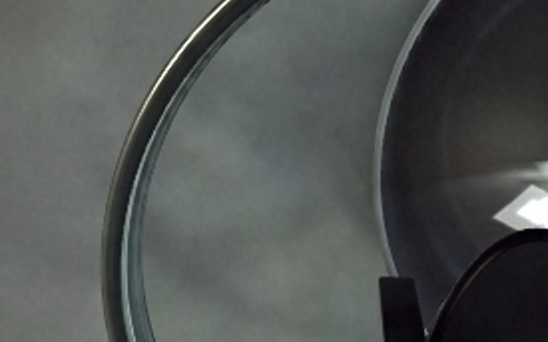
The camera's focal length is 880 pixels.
nearest pick (pixel column 483, row 311, pixel column 54, row 183) = pixel column 483, row 311
nearest pick (pixel column 62, row 74, pixel column 411, row 295) = pixel column 411, row 295
depth of pixel column 68, row 128 = 0.335 m
depth to pixel column 62, row 22 = 0.329 m
pixel column 50, row 88 depth from viewpoint = 0.334 m
distance pixel column 483, row 311 to pixel column 411, row 295 = 0.020 m
